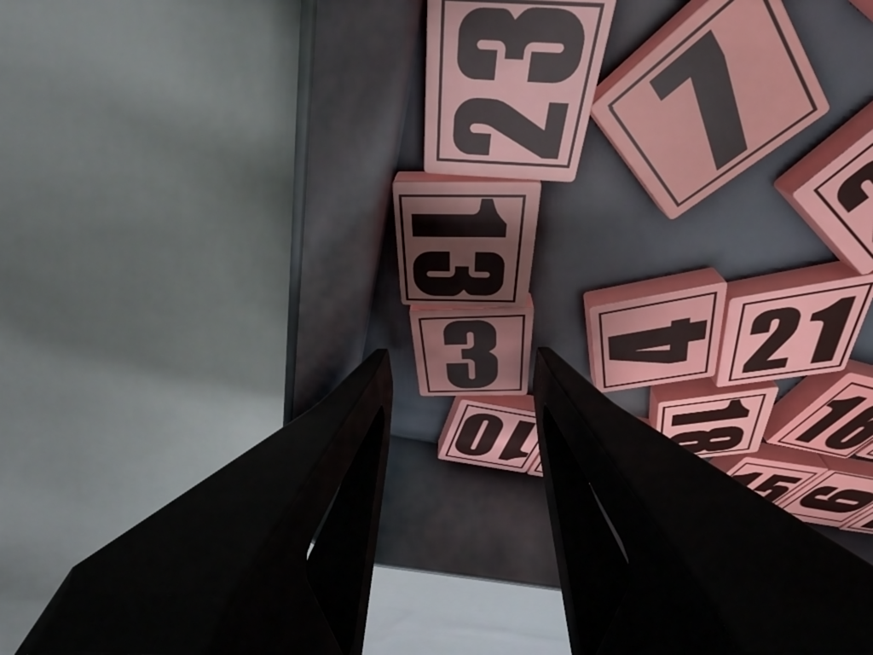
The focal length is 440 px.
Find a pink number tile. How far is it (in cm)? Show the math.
Location: (476, 350)
Edge pixels: (415, 355), (530, 343)
Apparent span = √((530 - 415)² + (355 - 343)²) = 116 px
Real span ≈ 3.0 cm
Distance from the camera = focal length × real span / apparent span = 440 × 3.0 / 116 = 11.4 cm
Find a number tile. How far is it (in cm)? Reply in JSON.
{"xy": [673, 342], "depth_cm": 11.0}
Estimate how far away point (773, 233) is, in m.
0.10
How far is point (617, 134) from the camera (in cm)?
8.2
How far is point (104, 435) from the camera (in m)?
0.16
